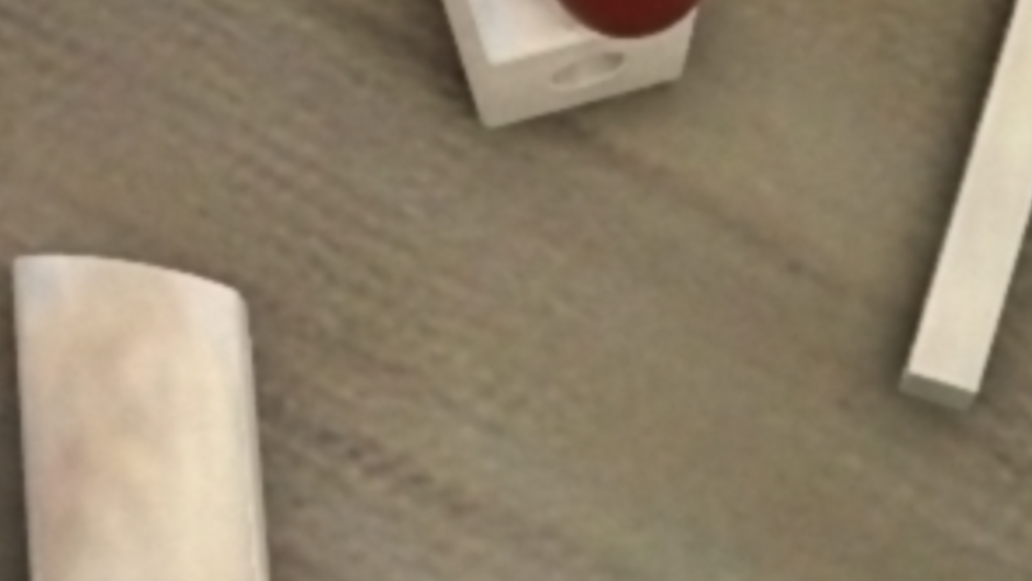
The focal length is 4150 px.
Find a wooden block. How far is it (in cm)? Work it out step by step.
Location: (141, 481)
Edges: (25, 464), (258, 447)
Span in pixels = sqrt((258 - 25)^2 + (464 - 447)^2) = 234 px
True span: about 3.2 cm
Depth = focal length * true span / span in pixels = 4150 * 3.2 / 234 = 56.8 cm
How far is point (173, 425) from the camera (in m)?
0.558
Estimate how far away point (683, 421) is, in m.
0.586
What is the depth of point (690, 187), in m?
0.597
